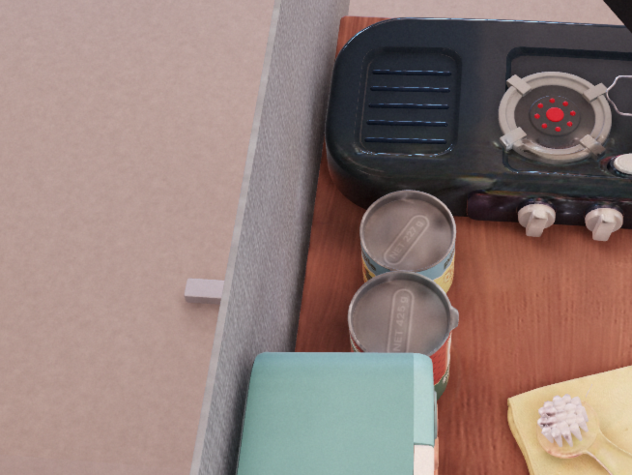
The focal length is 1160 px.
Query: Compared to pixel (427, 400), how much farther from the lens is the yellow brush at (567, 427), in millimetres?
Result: 107 millimeters.
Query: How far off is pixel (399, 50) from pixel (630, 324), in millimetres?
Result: 270 millimeters.
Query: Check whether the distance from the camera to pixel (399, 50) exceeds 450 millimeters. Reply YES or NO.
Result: YES.
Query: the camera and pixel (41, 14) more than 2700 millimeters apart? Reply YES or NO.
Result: NO.
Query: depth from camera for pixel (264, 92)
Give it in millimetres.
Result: 674 millimeters.
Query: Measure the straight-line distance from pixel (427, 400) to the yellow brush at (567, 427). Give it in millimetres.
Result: 149 millimeters.
